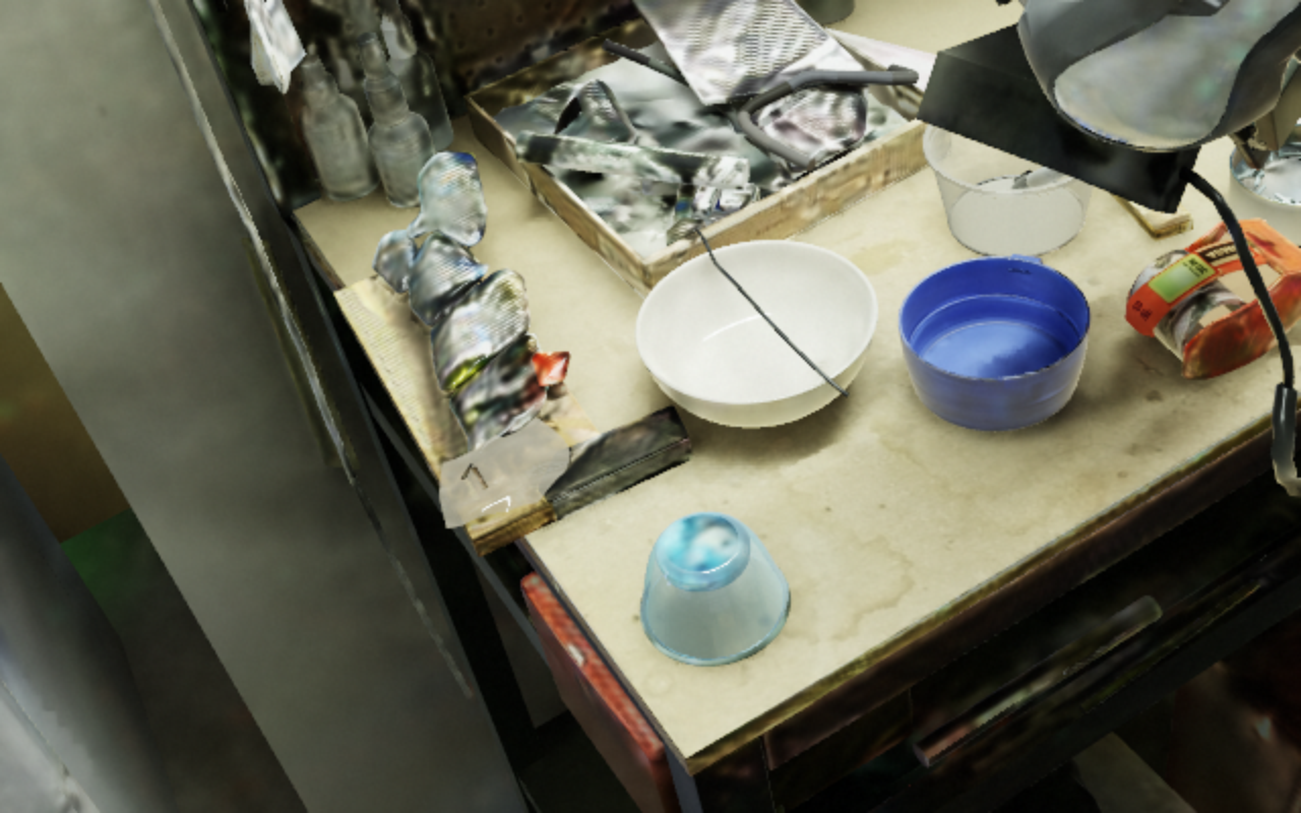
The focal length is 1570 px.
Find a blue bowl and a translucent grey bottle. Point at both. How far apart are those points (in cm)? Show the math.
Blue bowl: pixel (1007, 338), depth ≈ 94.7 cm
Translucent grey bottle: pixel (342, 141), depth ≈ 113.7 cm
Offset across the image ≈ 46.2 cm
Depth offset = 113.7 − 94.7 = 19.0 cm
Distance = √(offset across the image² + depth offset²) = √(46.2² + 19.0²) = 50.0 cm
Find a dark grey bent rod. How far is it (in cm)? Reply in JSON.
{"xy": [742, 120], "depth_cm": 106.6}
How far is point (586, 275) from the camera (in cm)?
106.3
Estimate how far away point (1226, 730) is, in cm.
134.3
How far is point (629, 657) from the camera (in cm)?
82.5
